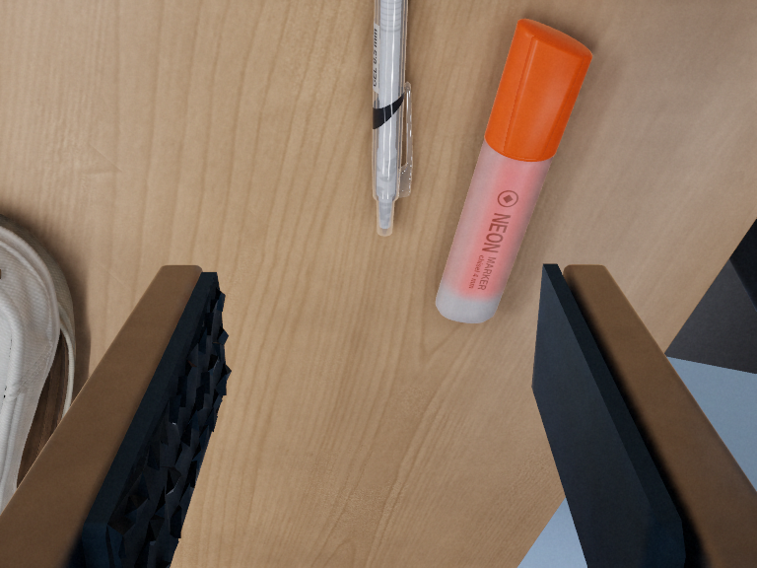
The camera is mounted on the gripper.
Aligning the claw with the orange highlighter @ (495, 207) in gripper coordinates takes 0.039 m to the right and 0.040 m down.
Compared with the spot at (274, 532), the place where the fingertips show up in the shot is higher.
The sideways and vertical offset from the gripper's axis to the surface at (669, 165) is 0.101 m to the right and 0.029 m down.
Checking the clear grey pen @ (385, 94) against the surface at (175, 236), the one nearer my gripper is the clear grey pen @ (385, 94).
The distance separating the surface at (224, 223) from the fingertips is 0.196 m.
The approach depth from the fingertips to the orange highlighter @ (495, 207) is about 0.162 m.
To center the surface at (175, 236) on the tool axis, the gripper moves 0.076 m to the left and 0.059 m down.
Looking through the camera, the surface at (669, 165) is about 0.289 m away.
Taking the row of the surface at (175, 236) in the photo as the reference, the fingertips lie below it.
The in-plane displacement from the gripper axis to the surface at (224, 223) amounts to 0.057 m to the left and 0.053 m down.
